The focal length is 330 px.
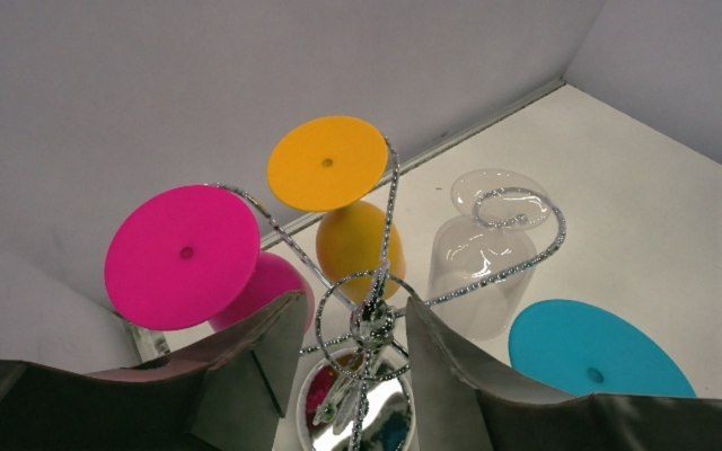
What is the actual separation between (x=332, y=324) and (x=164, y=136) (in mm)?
328

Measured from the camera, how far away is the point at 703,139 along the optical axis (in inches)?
31.09

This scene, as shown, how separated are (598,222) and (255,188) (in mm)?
627

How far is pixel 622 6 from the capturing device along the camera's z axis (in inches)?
31.12

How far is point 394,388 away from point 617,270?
0.444 meters

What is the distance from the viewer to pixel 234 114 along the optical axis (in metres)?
0.395

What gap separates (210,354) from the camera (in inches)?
3.07

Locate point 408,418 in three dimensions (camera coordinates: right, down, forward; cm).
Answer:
(5.9, 23.8, 40.5)

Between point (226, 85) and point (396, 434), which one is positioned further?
point (396, 434)

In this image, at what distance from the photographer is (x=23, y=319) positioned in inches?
12.10

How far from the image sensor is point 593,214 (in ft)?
2.091

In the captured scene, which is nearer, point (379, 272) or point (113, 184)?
point (379, 272)

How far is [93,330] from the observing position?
0.418 m

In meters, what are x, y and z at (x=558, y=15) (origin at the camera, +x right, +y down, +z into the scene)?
(0.425, -0.451, 0.707)

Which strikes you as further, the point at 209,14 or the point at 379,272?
the point at 209,14

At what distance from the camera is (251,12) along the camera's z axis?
12.99 inches

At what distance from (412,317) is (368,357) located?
45 mm
